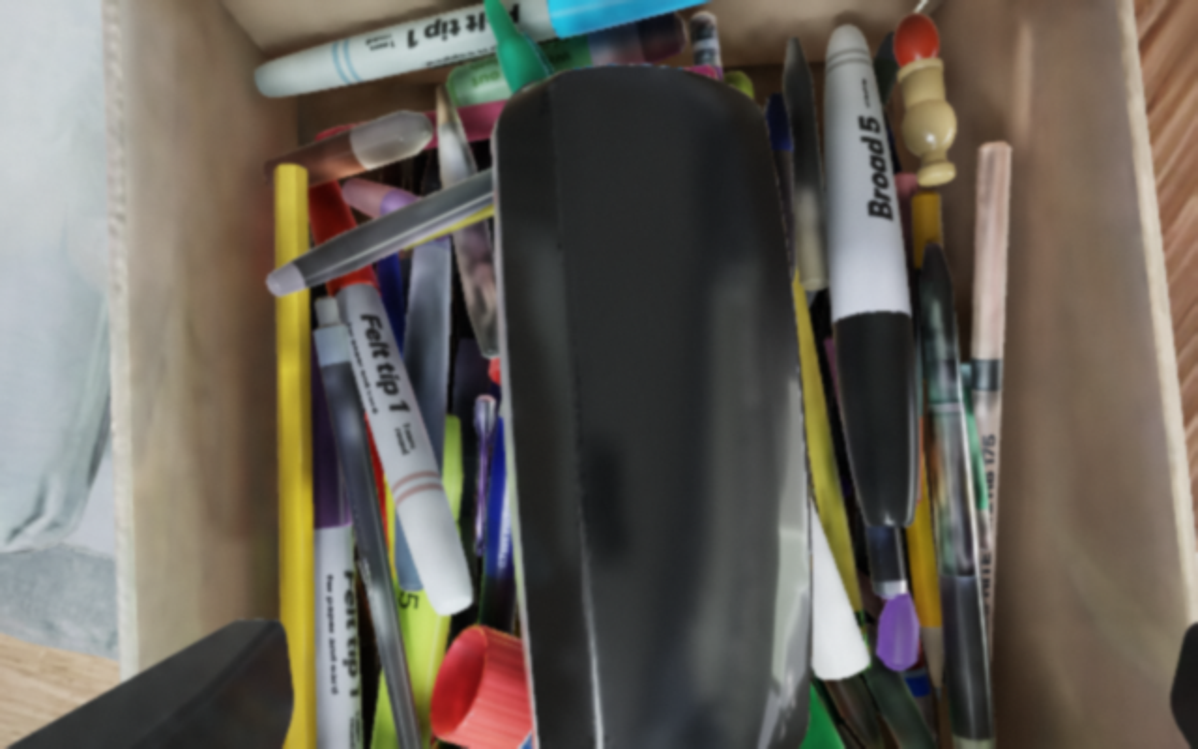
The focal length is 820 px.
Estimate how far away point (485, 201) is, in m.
0.20
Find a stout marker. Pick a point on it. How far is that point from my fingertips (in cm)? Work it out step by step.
Where the fingertips would meet: pixel (732, 670), depth ~ 7.7 cm
Stout marker: pixel (863, 249), depth ~ 20.4 cm
Ahead = object depth - fingertip depth = 20.4 - 7.7 = 12.7 cm
Right of the fingertips ~ 5.4 cm
Down from the fingertips ~ -5.9 cm
Distance = sqrt(ahead**2 + right**2 + down**2) = sqrt(12.7**2 + 5.4**2 + (-5.9)**2) = 15.0 cm
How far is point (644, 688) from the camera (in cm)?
16.5
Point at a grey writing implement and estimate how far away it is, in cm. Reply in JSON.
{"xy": [330, 351], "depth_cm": 19.7}
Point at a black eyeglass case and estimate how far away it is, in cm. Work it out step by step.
Location: (629, 399)
Edges: (503, 418), (804, 400)
Size in the image = sqrt((804 - 503)**2 + (418 - 400)**2) = 302 px
Real size ~ 6.6 cm
Depth = focal length * real size / size in the image = 820 * 6.6 / 302 = 17.9 cm
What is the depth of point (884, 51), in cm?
22.9
